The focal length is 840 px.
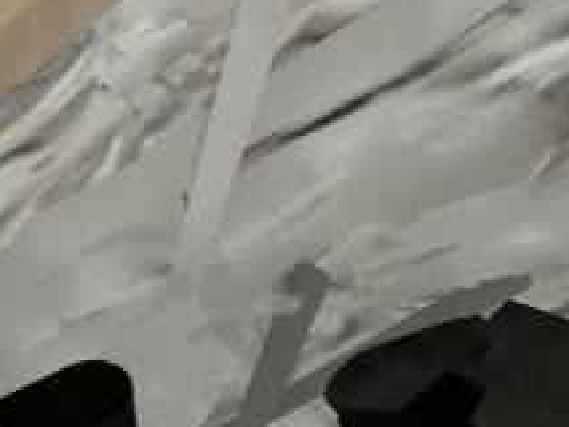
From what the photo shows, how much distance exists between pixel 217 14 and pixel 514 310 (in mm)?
76

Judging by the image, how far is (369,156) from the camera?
0.522 feet

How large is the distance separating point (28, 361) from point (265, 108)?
7.4 cm

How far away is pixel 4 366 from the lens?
17.9cm

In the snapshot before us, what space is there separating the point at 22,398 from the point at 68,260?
0.035m

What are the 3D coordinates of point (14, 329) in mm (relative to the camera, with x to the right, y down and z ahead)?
(-55, 24, 168)

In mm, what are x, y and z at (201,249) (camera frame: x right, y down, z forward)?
(-16, 7, 158)

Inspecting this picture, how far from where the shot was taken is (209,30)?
0.166 metres

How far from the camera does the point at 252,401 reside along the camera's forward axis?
0.194m

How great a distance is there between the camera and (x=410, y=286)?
0.192 m

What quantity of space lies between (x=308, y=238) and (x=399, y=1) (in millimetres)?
56

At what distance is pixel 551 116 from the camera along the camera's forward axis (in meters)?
0.162

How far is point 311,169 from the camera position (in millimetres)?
165

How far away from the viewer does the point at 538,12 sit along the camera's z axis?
0.459 ft

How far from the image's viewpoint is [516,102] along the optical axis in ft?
0.509

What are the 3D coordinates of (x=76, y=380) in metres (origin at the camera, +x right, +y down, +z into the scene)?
(-0.036, 0.029, 0.143)
